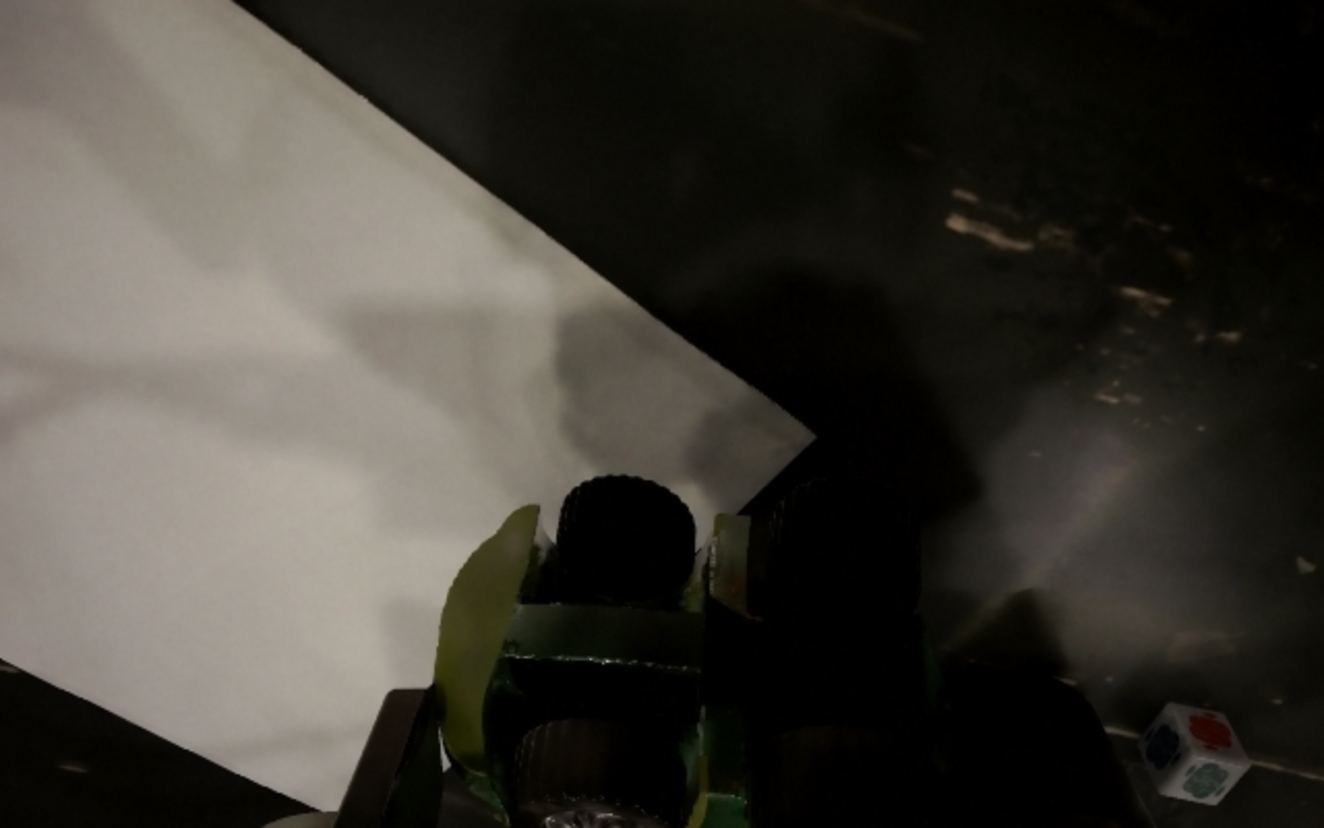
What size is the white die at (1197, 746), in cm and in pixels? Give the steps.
Actual span ≈ 2.5 cm
Edge pixels: (1158, 791), (1225, 716)
Span in the image = sqrt((1225 - 1158)^2 + (791 - 716)^2) = 101 px
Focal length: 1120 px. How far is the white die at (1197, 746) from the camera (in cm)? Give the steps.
Depth = focal length * actual span / span in the image = 1120 * 2.5 / 101 = 27.7 cm
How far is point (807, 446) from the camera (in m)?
0.226
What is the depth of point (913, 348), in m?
0.214
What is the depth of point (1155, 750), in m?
0.265
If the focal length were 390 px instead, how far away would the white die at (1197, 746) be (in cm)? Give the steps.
Depth = focal length * actual span / span in the image = 390 * 2.5 / 101 = 9.7 cm
